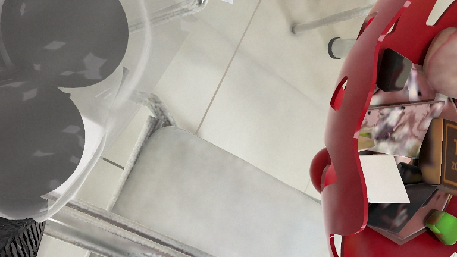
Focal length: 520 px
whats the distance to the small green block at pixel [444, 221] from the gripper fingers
316 mm.

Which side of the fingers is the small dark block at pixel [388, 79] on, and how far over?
Right: 155 mm.

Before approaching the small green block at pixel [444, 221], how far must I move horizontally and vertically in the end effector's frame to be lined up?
Right: 205 mm; down: 105 mm.

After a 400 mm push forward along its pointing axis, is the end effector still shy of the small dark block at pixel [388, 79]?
No.

